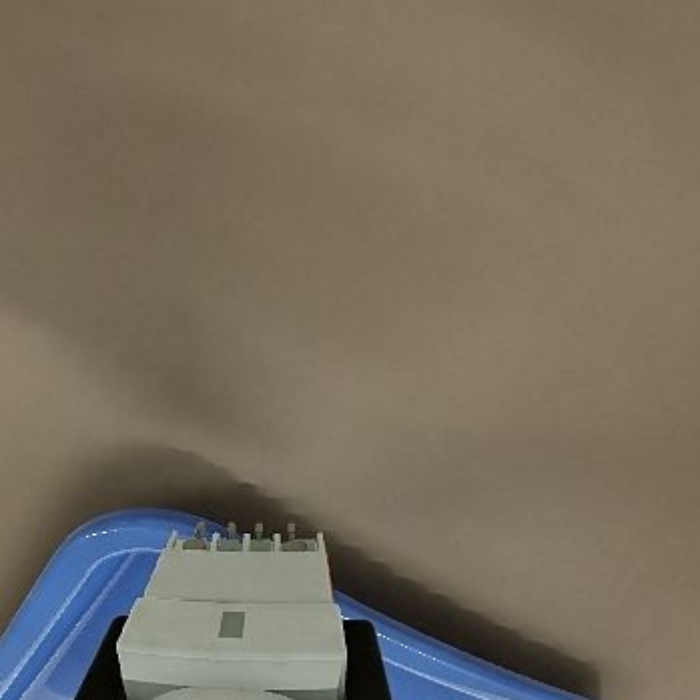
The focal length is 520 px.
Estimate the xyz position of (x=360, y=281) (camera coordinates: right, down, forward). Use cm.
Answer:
(0.3, -2.0, 15.1)

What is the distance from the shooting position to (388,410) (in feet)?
0.52

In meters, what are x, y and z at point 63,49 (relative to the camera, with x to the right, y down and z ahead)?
(-0.090, -0.096, 0.127)

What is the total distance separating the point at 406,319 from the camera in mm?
155

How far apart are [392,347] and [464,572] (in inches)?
3.46

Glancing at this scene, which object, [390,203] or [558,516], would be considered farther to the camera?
[558,516]

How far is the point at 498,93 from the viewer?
147 mm

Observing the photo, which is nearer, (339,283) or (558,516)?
(339,283)

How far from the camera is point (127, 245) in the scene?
0.462 ft

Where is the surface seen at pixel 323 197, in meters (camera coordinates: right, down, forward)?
(-0.007, -0.044, 0.146)

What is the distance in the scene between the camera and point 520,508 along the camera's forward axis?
17.1 centimetres

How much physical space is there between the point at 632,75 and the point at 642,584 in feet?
0.67

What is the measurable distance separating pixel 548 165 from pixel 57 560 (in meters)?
0.19

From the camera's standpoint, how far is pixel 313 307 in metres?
0.15

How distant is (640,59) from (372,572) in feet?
0.69

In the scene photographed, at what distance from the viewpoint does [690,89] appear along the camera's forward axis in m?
0.15

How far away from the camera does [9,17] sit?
12.1cm

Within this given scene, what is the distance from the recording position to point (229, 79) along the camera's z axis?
0.447ft

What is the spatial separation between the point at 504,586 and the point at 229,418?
0.12 m

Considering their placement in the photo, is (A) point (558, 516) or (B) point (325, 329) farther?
(A) point (558, 516)

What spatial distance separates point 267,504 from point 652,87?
202 millimetres
